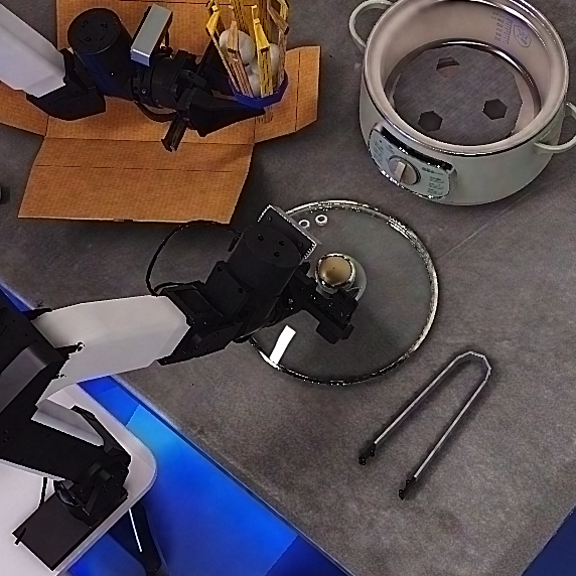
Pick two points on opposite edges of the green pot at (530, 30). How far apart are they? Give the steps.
Real size ≈ 25.0 cm
Edge pixels: (359, 118), (567, 67)
Size in the image = √((567 − 359)² + (118 − 67)²) = 214 px
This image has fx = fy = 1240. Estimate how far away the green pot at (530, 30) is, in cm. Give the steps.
Depth = focal length × real size / size in the image = 1240 × 25.0 / 214 = 144.9 cm
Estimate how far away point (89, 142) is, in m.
1.51
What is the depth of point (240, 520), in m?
2.12
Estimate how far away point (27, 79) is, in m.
1.40
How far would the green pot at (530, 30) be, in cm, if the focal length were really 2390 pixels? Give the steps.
Depth = focal length × real size / size in the image = 2390 × 25.0 / 214 = 279.2 cm
